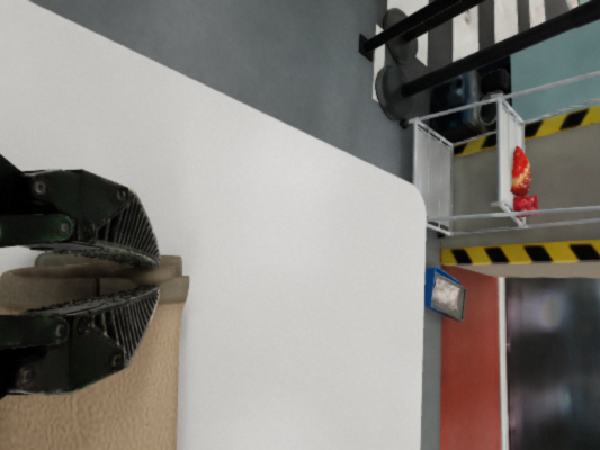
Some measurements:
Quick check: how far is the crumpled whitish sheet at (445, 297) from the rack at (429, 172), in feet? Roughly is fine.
about 2 ft
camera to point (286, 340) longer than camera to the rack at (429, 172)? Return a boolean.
false
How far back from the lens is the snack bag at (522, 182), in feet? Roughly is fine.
about 5 ft
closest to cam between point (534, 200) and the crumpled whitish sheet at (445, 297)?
point (534, 200)
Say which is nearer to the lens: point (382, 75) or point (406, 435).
point (406, 435)
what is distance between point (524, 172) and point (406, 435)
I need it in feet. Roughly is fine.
about 5 ft
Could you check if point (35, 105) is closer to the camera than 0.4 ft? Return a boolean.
false
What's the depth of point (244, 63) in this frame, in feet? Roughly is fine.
about 4 ft
